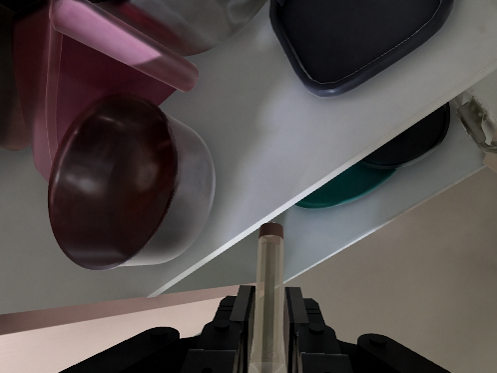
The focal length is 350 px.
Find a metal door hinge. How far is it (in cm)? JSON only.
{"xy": [473, 109], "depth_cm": 41.9}
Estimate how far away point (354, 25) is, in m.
0.293
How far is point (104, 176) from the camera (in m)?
0.389
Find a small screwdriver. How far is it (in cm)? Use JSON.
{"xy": [270, 275], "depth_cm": 15.8}
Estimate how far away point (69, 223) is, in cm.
34.6
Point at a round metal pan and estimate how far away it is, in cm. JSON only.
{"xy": [112, 201], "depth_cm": 39.4}
